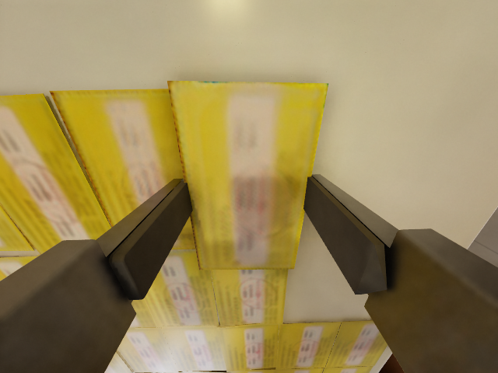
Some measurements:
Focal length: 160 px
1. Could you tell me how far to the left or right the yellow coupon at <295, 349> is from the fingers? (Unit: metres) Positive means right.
+0.047
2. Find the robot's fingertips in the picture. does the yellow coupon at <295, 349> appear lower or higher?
lower
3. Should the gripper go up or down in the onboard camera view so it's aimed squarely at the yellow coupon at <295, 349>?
down
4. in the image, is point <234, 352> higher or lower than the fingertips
lower
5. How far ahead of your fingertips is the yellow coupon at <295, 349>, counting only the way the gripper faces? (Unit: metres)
0.013
